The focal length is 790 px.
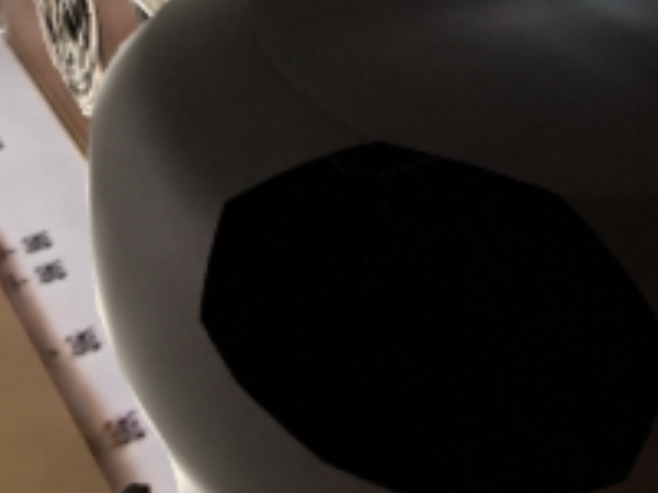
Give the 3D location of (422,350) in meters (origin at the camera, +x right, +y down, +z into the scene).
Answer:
(0.006, 0.006, 0.049)

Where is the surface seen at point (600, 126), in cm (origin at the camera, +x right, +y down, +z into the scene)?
(0.6, -0.3, 2.0)

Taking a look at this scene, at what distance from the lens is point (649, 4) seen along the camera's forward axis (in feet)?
0.08

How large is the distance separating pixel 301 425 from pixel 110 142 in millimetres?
36

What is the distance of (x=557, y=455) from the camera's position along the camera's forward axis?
0.147 ft

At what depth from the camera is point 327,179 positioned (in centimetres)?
4.0

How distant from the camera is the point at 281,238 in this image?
4.1cm

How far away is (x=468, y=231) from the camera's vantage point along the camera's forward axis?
0.139 feet

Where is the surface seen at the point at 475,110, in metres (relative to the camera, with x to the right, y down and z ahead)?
(0.003, -0.003, 0.019)

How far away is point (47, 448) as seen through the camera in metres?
0.18

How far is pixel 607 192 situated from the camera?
0.058 ft

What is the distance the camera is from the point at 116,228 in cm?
2.0

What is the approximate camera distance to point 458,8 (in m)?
0.02
